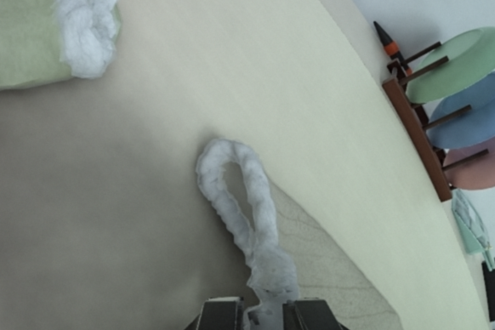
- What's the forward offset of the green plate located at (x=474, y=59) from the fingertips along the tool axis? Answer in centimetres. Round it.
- Around 21 centimetres to go.
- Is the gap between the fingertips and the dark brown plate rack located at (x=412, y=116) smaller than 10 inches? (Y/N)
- N
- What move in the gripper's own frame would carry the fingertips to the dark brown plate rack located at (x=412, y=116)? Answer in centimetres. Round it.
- Move 22 centimetres right, 10 centimetres up and 30 centimetres forward.
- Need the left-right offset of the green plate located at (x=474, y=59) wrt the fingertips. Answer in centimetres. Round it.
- 27 centimetres right.
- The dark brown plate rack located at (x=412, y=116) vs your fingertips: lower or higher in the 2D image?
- In the 2D image, the dark brown plate rack located at (x=412, y=116) appears higher than the fingertips.
